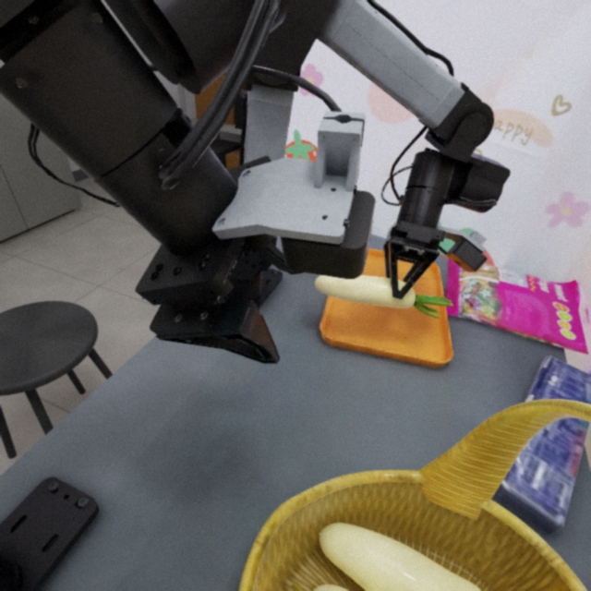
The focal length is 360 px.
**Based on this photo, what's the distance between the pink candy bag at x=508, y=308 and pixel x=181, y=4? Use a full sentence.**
As the crow flies, the pink candy bag at x=508, y=308 to pixel x=181, y=4 is 67.6 centimetres.

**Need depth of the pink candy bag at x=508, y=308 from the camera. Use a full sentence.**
The pink candy bag at x=508, y=308 lies at roughly 64.5 centimetres from the camera.

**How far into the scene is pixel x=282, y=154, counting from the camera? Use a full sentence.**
Along the camera's viewing axis, pixel x=282, y=154 is 46.9 centimetres out.

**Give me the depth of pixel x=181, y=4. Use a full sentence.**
The depth at pixel x=181, y=4 is 14.4 centimetres.

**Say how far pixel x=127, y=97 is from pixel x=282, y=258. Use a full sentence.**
Measured point to point, pixel x=127, y=97 and pixel x=282, y=258 are 16.7 centimetres apart.

